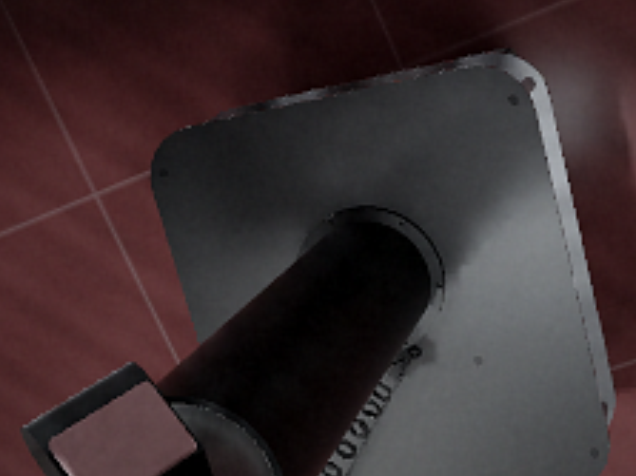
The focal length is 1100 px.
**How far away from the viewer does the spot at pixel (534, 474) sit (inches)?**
Roughly 58.1in.

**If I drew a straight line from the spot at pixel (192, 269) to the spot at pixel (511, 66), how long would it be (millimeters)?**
Somewhere around 516mm.

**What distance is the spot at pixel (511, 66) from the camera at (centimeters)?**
About 147.9cm from the camera.

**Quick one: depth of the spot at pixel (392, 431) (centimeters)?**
Approximately 152.3cm.

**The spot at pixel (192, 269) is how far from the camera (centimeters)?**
I'd say 154.7cm.

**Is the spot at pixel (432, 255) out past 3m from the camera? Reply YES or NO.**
NO

